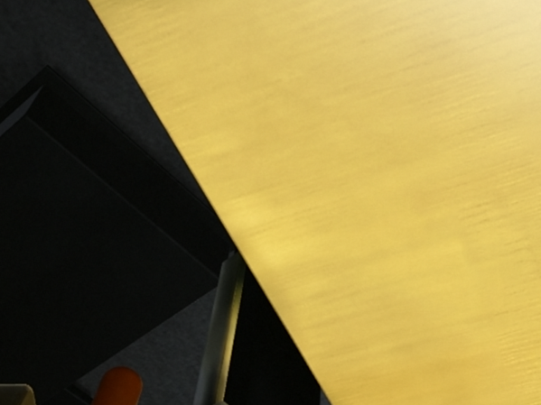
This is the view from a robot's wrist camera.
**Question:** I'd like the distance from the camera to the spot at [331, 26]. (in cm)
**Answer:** 34.6

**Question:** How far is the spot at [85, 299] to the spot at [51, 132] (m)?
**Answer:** 0.277

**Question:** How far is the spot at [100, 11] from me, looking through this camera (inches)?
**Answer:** 13.9

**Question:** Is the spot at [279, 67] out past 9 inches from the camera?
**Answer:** yes

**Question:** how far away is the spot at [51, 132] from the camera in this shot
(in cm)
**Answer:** 111.3

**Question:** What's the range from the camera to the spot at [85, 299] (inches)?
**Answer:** 49.9

